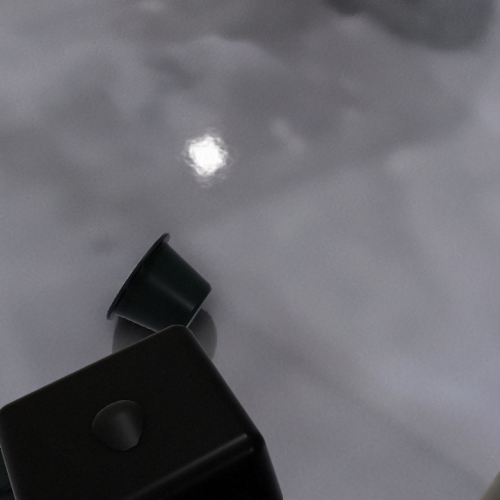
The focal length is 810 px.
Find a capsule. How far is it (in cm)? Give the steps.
Pixel: (180, 286)
Edge pixels: (131, 271), (196, 315)
Apparent size = √((196 - 131)² + (315 - 271)²) = 78 px
Real size ≈ 2.8 cm
Distance = focal length × real size / apparent size = 810 × 2.8 / 78 = 29.1 cm
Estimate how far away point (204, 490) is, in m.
0.136
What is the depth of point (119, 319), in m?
0.308
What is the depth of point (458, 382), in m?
0.307
